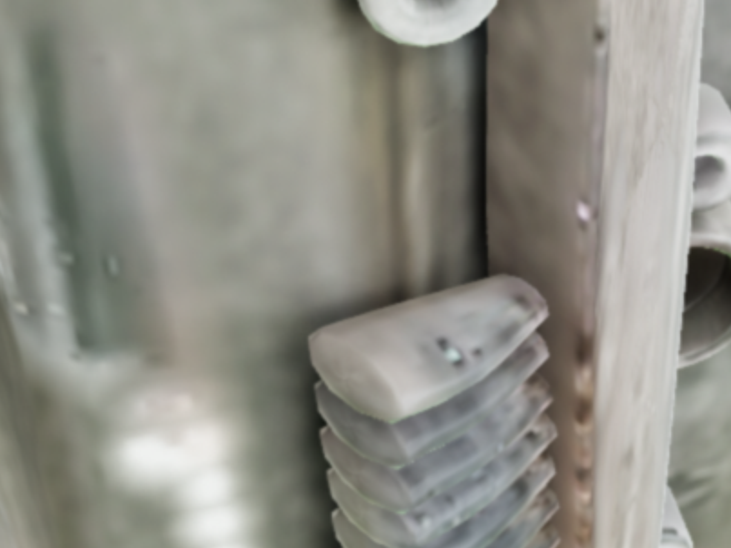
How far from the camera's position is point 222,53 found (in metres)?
0.157

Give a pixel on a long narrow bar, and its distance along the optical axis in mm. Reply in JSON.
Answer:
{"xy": [543, 372], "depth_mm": 187}

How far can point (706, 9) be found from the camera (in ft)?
0.648

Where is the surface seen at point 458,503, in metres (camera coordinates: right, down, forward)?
(0.010, 0.025, 0.175)

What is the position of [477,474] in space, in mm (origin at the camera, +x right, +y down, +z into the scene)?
(12, 22, 178)

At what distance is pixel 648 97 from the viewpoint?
0.167m

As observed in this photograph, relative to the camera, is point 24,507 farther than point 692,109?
Yes

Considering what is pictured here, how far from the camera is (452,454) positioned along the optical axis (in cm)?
17.2

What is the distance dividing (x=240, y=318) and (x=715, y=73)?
0.072 meters

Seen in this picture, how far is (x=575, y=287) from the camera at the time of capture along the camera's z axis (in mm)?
176

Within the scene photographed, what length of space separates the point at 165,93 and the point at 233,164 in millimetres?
10

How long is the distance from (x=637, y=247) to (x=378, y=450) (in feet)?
0.123

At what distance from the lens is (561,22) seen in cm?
16.0

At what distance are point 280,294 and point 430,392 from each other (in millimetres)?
21

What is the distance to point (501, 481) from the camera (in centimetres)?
18.0

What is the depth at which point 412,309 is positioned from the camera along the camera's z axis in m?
0.172
